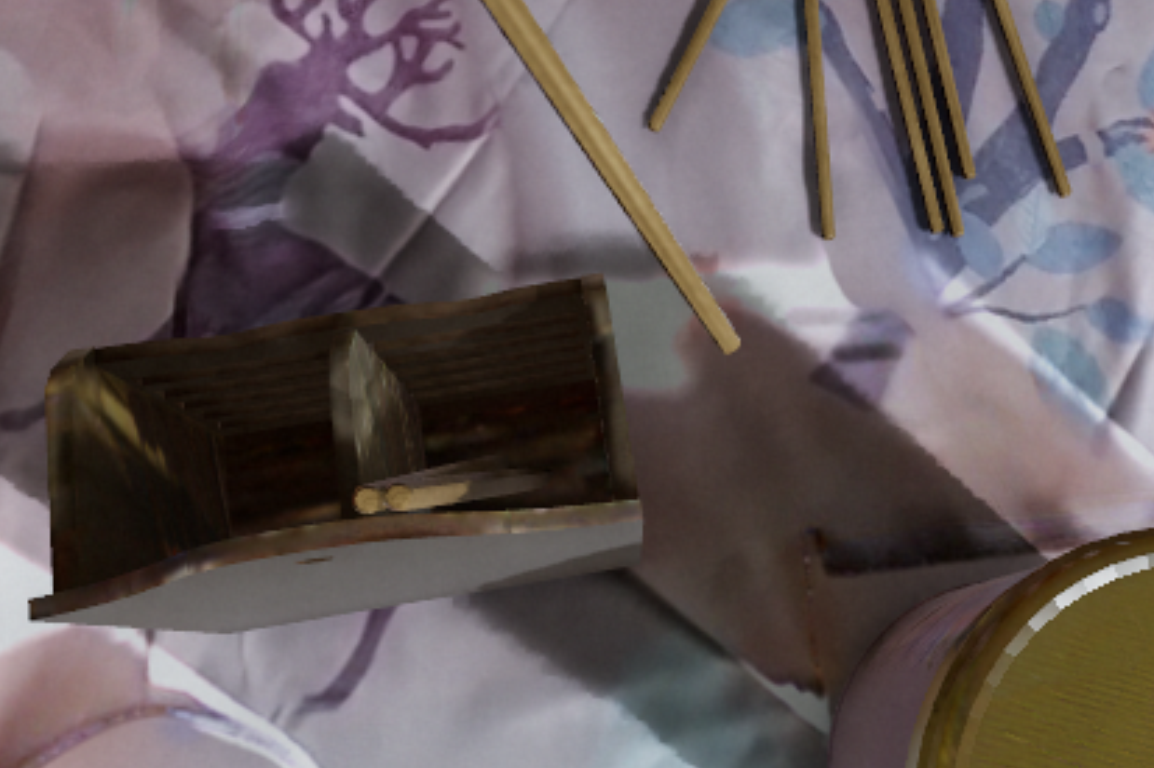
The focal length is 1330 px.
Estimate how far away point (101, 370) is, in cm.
34.6
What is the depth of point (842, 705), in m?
0.440
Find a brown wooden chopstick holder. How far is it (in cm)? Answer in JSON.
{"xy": [183, 459], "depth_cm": 40.2}
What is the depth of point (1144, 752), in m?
0.283
